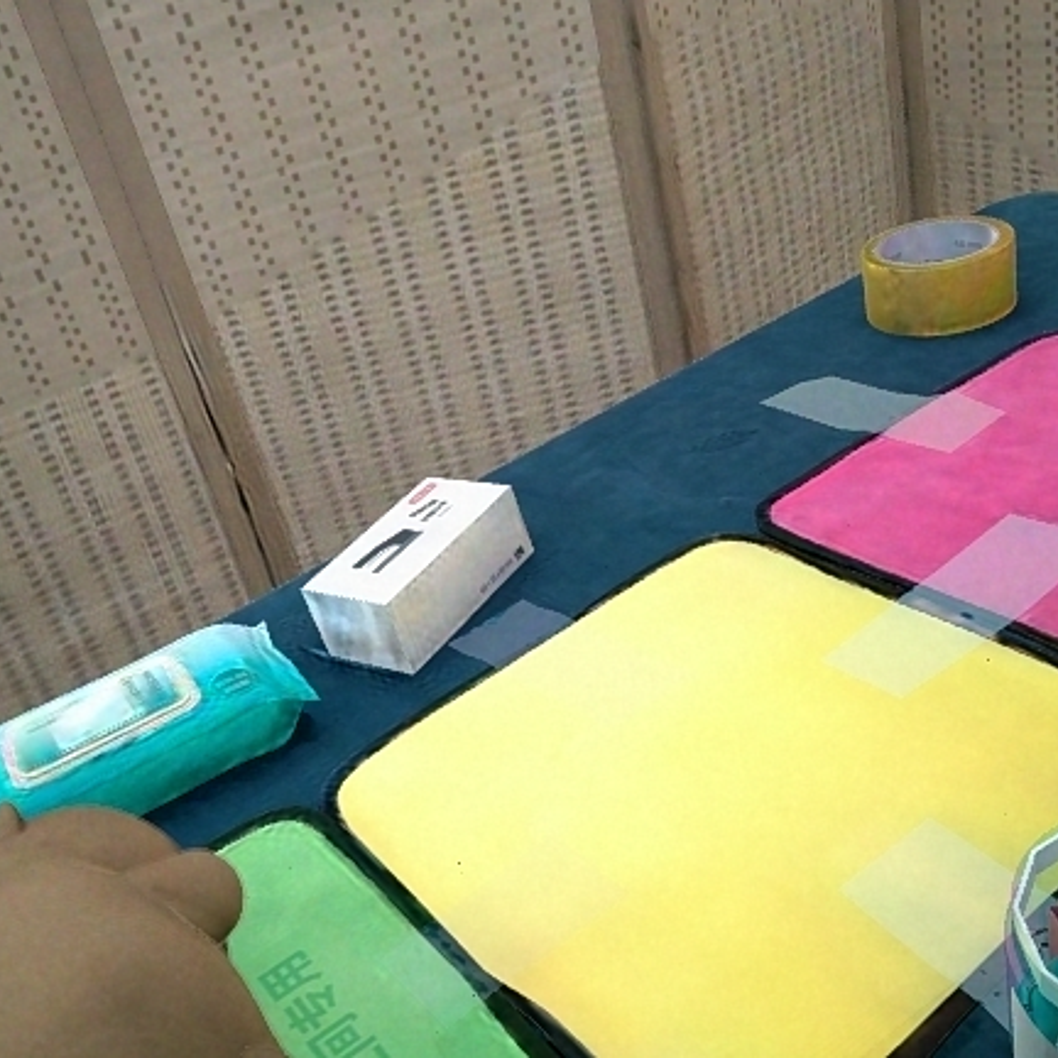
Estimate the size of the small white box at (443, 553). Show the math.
True size ≈ 14.5 cm
Opposite edges: (330, 655), (513, 492)
Size in the image = √((513 − 330)² + (655 − 492)²) = 245 px
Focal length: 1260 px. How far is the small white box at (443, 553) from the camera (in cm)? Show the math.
Distance = focal length × true size / size in the image = 1260 × 14.5 / 245 = 74.6 cm
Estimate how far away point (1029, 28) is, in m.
1.383
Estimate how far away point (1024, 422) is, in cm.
74.3
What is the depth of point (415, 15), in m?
1.135
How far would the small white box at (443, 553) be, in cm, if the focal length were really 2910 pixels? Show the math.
Distance = focal length × true size / size in the image = 2910 × 14.5 / 245 = 172.2 cm
